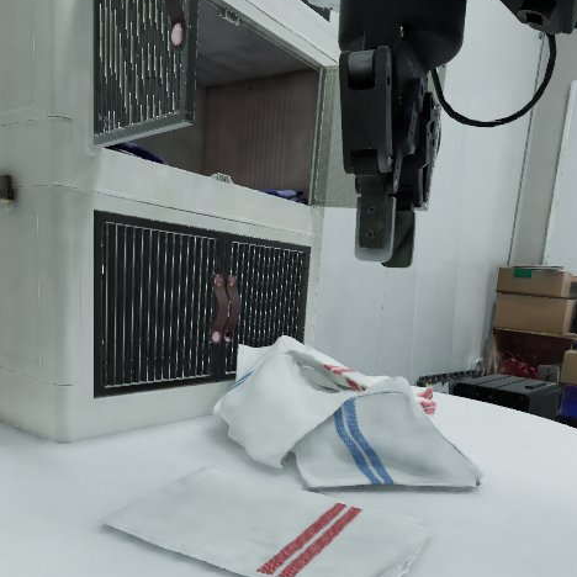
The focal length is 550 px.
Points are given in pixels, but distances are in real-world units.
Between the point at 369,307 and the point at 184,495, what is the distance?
129.0cm

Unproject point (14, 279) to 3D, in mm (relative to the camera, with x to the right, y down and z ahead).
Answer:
(-306, -1, 641)

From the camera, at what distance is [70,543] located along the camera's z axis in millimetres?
368

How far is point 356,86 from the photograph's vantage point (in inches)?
12.47

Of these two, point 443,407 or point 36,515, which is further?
point 443,407

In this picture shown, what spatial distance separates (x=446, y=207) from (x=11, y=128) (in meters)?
1.686

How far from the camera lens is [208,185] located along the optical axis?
73.5 centimetres

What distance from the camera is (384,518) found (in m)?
0.428

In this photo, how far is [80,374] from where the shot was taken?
597 millimetres

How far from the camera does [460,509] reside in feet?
1.549

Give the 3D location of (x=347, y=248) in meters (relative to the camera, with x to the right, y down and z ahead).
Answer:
(0.167, -0.090, 1.561)

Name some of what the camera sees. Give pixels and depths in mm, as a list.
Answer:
- blue striped towel (368,429): 543 mm
- white towel (250,538): 381 mm

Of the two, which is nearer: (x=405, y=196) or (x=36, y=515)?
(x=405, y=196)

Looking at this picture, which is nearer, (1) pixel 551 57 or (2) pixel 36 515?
(2) pixel 36 515

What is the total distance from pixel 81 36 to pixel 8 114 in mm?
119

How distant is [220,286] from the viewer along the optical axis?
753 millimetres

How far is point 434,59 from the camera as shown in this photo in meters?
0.366

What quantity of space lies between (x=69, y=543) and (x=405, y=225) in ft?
1.061
